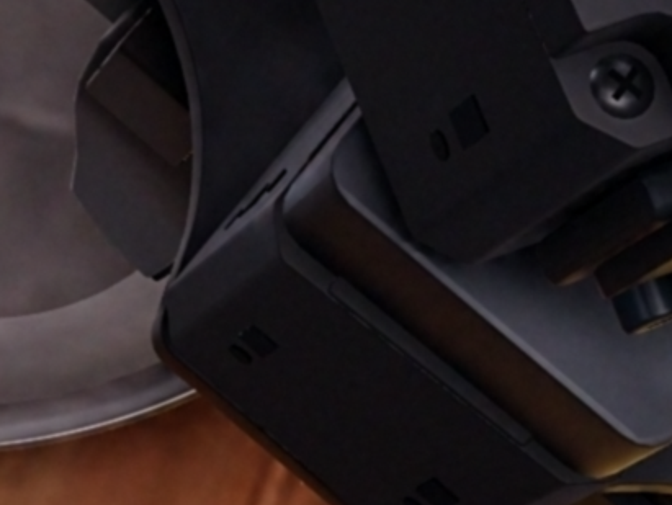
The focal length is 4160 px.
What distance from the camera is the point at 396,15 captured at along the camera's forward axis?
0.808 feet

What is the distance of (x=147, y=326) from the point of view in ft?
1.296

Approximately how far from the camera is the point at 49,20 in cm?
41.3

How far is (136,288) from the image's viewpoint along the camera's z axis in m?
0.399

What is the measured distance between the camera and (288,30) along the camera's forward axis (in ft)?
1.005

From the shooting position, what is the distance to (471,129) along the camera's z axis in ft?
0.791

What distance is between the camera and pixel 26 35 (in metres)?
0.412

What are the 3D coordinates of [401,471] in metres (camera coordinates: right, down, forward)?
(0.005, 0.015, 0.287)

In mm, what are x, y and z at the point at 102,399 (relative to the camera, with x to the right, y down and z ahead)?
(-20, 13, 362)

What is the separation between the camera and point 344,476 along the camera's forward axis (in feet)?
0.969

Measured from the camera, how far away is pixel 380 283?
0.866ft
